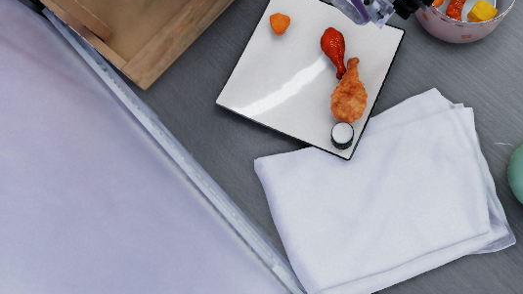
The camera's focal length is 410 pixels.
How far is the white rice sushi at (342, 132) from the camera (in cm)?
57.1
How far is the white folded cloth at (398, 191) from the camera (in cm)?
57.4
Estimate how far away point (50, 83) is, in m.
0.477
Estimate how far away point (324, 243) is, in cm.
56.0
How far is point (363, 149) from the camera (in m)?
0.584
